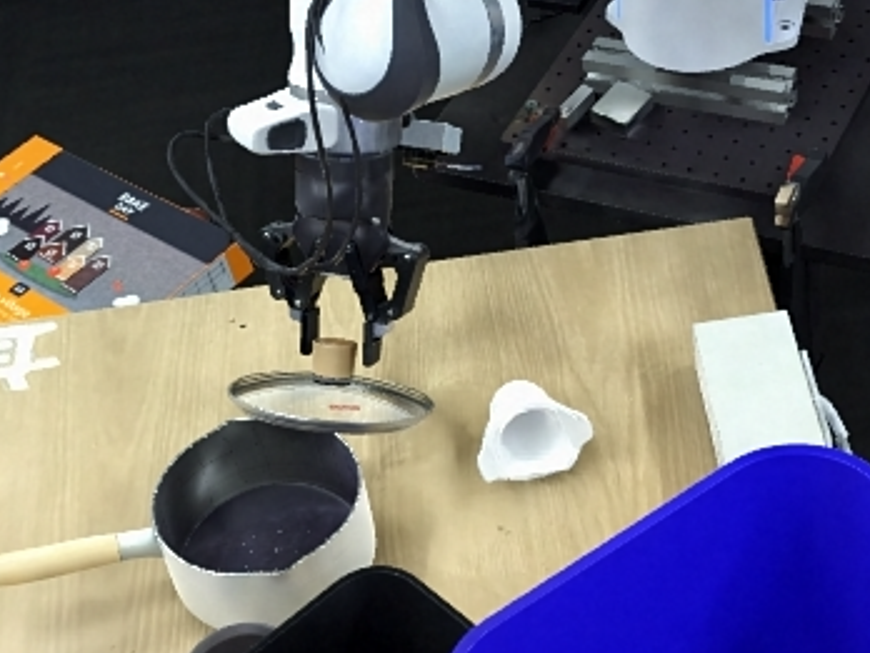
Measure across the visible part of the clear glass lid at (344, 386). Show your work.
Actual size ≈ 15.7 cm
Edges: (228, 386), (409, 386)
Size in the image = 409 − 228 = 181 px
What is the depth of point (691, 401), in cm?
159.1
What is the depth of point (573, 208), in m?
1.847
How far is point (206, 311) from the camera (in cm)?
177.5
